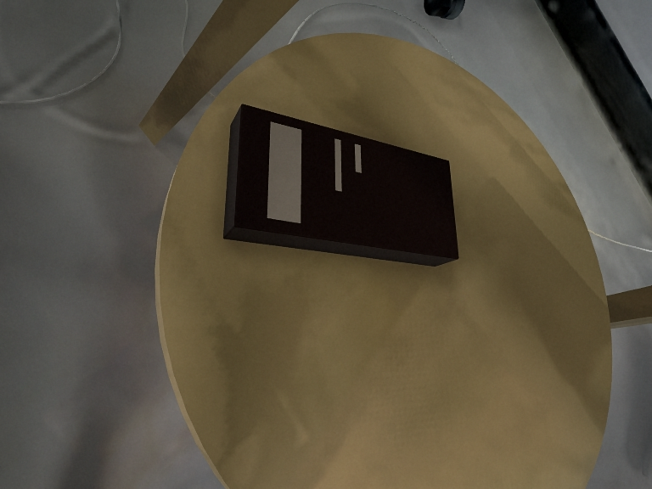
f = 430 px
Operator: How much greater is the camera distance to the point at (413, 208) than to the point at (248, 222)?
Robot: 54 millimeters
Operator: Work out how far the dark brown small box at (276, 162) is from the camera's viewpoint.
Robot: 235 millimeters
Operator: distance from camera to the point at (287, 147)?
Robot: 241 millimeters
